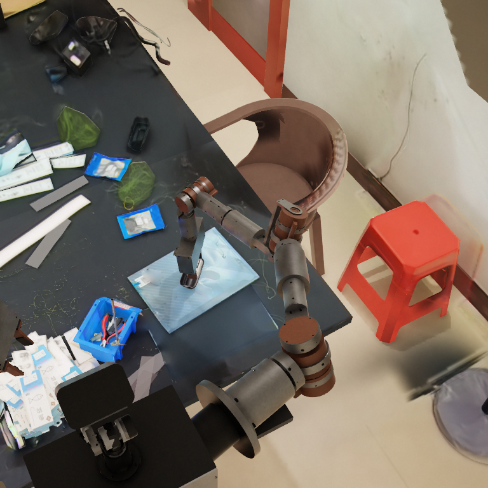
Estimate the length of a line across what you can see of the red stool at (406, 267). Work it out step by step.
True size ≈ 45.8 cm
Endpoints: (363, 302), (452, 231)
Apparent size = sqrt((452 - 363)^2 + (302 - 231)^2) = 114 px
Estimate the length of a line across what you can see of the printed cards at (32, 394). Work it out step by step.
True size ≈ 5.8 cm
Endpoints: (23, 398), (45, 391)
Apparent size = sqrt((45 - 23)^2 + (398 - 391)^2) = 23 px
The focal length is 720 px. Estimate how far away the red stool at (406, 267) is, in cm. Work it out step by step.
Distance from the camera = focal length * true size / apparent size = 720 * 45.8 / 114 = 289.3 cm
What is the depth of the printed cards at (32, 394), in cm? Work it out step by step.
Distance from the camera = focal length * true size / apparent size = 720 * 5.8 / 23 = 181.6 cm
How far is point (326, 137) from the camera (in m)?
2.605
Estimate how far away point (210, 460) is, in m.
1.241
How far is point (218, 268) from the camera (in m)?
2.197
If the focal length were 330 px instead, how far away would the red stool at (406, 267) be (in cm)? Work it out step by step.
Distance from the camera = focal length * true size / apparent size = 330 * 45.8 / 114 = 132.6 cm
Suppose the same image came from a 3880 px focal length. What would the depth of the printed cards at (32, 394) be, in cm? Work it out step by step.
Distance from the camera = focal length * true size / apparent size = 3880 * 5.8 / 23 = 978.4 cm
